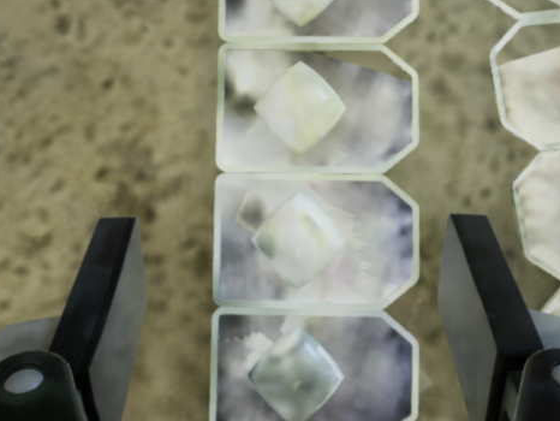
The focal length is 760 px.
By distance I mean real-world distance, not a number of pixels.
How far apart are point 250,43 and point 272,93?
0.01m

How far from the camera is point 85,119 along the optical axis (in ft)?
0.55

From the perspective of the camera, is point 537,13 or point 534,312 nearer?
point 534,312

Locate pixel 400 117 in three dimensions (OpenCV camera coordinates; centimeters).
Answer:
(2.7, -2.0, 16.6)

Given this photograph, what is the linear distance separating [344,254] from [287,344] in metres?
0.02

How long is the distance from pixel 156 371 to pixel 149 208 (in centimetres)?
3.5

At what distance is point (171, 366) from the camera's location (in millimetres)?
168

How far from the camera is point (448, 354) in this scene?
167 mm

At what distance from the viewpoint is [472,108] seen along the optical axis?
16.6 cm

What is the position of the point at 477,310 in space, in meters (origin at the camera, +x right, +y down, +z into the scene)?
(0.031, 0.016, 0.120)

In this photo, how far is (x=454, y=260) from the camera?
0.444 feet

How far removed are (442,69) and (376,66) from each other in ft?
0.05

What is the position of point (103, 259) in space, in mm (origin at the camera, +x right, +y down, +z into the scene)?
(-29, 8, 126)

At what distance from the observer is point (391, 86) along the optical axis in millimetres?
166

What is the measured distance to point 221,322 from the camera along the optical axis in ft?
0.54

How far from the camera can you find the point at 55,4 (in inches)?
6.59

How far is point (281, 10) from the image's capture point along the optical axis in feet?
0.54

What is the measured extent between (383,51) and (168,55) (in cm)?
4.8

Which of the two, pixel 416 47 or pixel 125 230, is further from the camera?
pixel 416 47

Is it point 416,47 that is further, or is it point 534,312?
point 416,47
